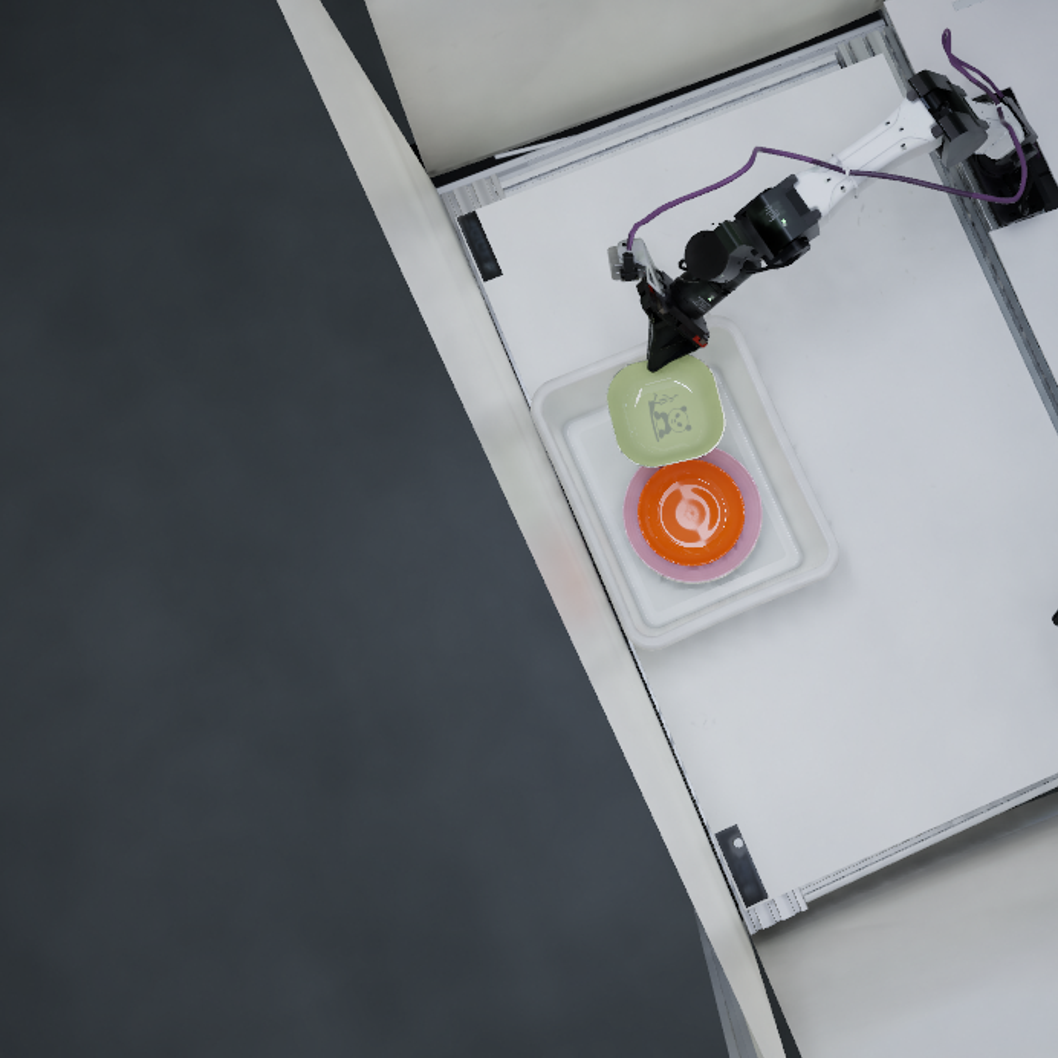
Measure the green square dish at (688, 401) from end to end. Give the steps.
True span ~ 14.4 cm
Endpoints: (611, 423), (719, 397)
Span in the image = sqrt((719 - 611)**2 + (423 - 397)**2) = 111 px
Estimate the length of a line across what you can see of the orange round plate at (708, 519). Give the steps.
True span ~ 15.2 cm
Endpoints: (637, 512), (744, 512)
Span in the image = 744 - 637 = 107 px
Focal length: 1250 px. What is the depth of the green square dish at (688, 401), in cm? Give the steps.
Distance from the camera = focal length * true span / span in the image = 1250 * 14.4 / 111 = 162.2 cm
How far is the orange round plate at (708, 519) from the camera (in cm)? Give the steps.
Distance from the camera = focal length * true span / span in the image = 1250 * 15.2 / 107 = 177.6 cm
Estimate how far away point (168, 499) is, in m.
2.541
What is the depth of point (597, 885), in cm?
247.9
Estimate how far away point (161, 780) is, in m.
2.465
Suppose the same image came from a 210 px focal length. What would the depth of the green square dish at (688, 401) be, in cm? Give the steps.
Distance from the camera = focal length * true span / span in the image = 210 * 14.4 / 111 = 27.2 cm
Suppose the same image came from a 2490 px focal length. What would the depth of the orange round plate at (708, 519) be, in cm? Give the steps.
Distance from the camera = focal length * true span / span in the image = 2490 * 15.2 / 107 = 353.7 cm
